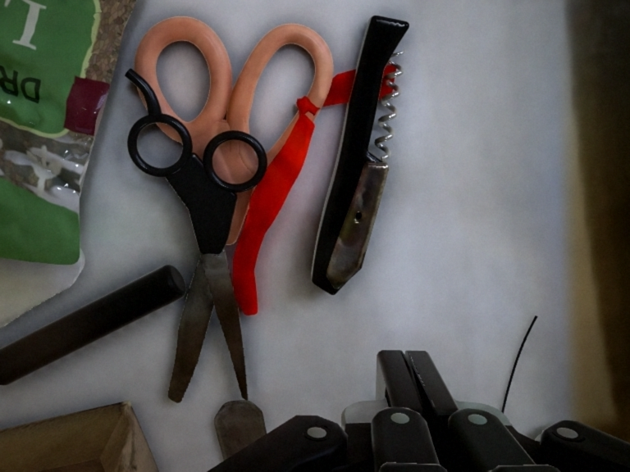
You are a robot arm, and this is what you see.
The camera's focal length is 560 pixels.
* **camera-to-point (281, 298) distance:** 29 centimeters
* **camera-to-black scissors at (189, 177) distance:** 25 centimeters
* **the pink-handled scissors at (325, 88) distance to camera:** 25 centimeters
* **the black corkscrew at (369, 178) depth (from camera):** 25 centimeters
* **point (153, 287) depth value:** 27 centimeters
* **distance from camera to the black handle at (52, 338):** 27 centimeters
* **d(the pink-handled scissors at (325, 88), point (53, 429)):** 22 centimeters
